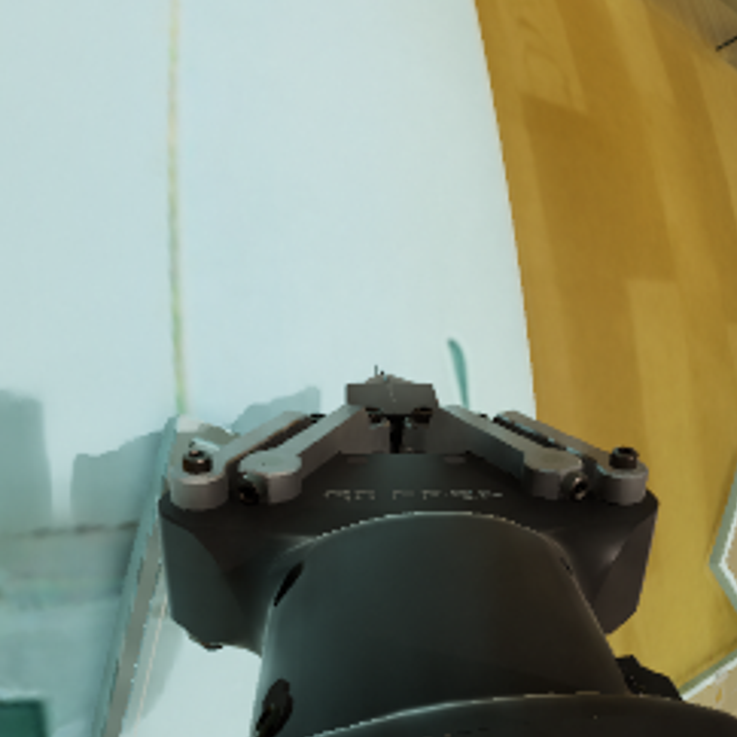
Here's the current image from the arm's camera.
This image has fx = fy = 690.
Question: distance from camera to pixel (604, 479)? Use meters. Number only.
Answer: 0.120

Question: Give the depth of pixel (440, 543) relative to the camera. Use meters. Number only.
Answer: 0.085

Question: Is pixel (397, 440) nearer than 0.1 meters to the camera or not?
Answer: No

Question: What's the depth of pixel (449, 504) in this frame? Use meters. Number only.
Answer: 0.123

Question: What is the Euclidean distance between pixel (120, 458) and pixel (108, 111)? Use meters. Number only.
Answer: 0.128

